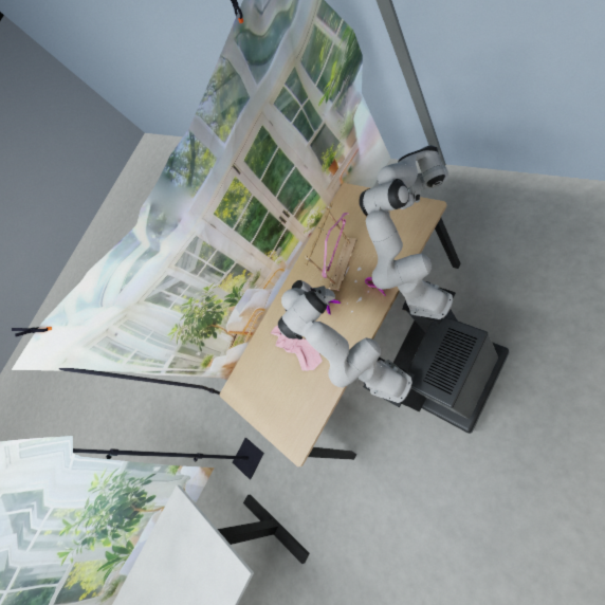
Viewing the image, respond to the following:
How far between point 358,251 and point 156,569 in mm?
2164

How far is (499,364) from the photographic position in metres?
2.210

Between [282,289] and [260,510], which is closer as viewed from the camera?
[282,289]

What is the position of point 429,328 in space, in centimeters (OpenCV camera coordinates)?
(65.0, 13.2, 196.1)

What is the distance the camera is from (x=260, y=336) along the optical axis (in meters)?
2.384

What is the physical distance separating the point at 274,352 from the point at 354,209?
39.63 inches

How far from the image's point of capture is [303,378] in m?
2.129

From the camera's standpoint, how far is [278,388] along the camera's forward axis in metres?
2.185

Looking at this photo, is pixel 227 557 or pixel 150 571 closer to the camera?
pixel 227 557

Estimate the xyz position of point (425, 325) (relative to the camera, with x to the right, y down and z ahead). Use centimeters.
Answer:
(68.6, 12.7, 214.0)

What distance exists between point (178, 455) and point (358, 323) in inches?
55.56

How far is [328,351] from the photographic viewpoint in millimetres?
1484

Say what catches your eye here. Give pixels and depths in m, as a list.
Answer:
- wooden rack (347, 250): 2.262 m

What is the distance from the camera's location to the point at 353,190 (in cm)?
241.3

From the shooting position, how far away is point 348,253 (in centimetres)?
225.0

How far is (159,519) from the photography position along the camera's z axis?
7.512ft

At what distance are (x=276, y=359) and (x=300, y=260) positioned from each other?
64.3cm

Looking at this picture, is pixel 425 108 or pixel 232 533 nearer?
pixel 232 533
